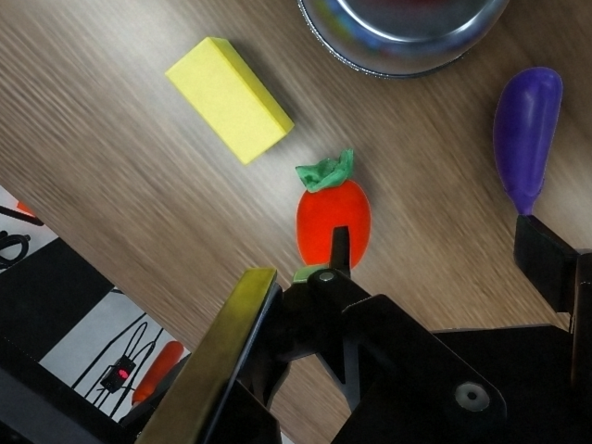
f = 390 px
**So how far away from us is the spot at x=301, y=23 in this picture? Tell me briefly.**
The camera is 8.2 in from the spot at x=301, y=23.

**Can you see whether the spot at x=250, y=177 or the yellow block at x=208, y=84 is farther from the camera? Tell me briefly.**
That's the spot at x=250, y=177.

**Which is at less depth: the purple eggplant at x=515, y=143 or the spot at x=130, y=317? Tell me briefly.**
The purple eggplant at x=515, y=143, I think.

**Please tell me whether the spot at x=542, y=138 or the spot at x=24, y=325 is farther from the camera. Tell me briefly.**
The spot at x=24, y=325 is the farther one.

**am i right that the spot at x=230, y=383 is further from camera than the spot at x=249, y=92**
nope

